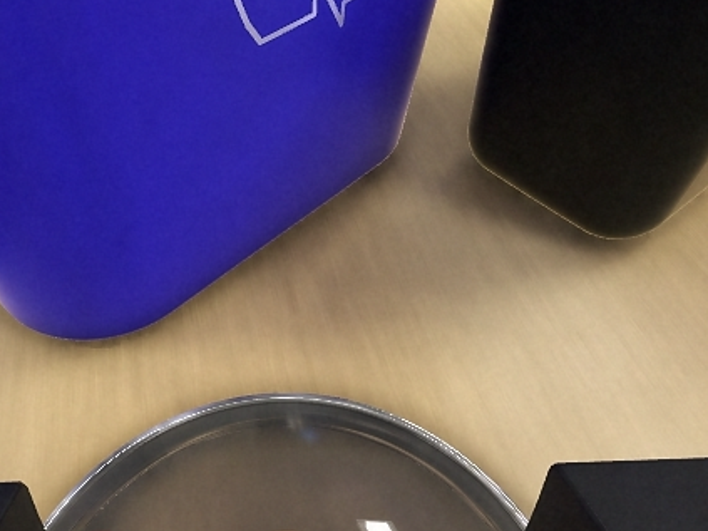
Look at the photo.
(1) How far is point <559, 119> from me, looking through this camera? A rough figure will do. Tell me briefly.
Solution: Point <559, 119> sits about 28 cm away.
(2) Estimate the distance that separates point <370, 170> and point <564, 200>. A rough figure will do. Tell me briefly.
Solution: Around 9 cm, point to point.
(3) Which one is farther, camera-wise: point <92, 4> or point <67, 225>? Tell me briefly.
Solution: point <67, 225>
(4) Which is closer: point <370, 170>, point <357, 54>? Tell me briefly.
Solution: Point <357, 54> is nearer.
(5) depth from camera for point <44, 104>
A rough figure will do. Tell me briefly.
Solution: It's 15 cm away.
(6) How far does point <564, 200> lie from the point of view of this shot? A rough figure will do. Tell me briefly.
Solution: The camera is 29 cm from point <564, 200>.
